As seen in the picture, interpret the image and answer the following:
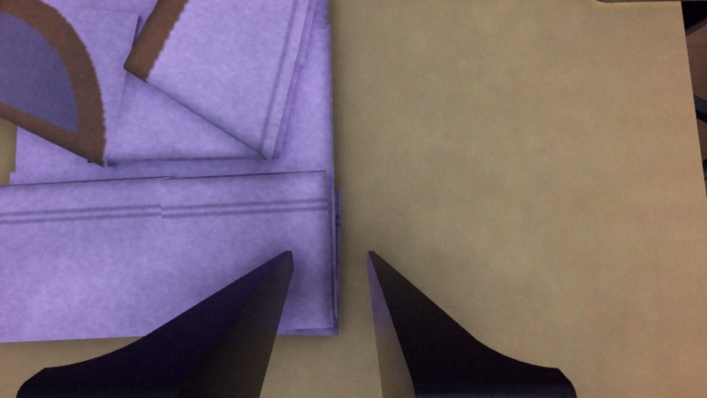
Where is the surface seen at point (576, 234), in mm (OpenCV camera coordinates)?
(121, 19, 158)

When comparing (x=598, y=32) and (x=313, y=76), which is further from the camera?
(x=598, y=32)

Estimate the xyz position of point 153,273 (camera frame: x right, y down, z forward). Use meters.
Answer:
(-0.095, 0.035, 0.139)

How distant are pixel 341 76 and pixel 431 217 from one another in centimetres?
9.4

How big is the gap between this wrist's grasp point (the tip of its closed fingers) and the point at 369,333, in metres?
0.05

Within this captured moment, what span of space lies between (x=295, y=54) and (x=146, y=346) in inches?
5.09

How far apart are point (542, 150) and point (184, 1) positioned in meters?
0.20

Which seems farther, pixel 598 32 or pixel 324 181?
pixel 598 32

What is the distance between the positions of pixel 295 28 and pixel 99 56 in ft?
0.32

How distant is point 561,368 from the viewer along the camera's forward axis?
5.99 inches

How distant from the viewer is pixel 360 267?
6.19 inches

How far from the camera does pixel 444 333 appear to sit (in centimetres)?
7.0

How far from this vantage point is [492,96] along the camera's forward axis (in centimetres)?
16.6

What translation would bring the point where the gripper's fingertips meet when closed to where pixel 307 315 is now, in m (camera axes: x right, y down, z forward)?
(-0.011, 0.028, 0.006)

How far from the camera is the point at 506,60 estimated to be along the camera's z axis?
16.8 cm

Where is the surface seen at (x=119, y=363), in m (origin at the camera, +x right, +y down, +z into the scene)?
(-0.048, 0.034, 0.060)

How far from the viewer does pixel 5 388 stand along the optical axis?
5.99 inches

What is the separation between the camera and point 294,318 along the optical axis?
0.14 metres

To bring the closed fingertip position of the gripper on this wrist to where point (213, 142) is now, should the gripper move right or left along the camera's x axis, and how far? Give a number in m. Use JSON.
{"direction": "left", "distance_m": 0.058}

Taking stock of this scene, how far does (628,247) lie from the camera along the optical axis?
158mm

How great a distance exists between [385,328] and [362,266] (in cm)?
7.1

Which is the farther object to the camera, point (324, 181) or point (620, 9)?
point (620, 9)

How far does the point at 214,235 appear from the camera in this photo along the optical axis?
14.1 cm

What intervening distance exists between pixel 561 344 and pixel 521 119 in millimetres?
122

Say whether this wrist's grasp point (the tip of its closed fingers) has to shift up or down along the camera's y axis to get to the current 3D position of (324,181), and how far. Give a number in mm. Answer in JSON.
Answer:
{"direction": "up", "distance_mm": 35}
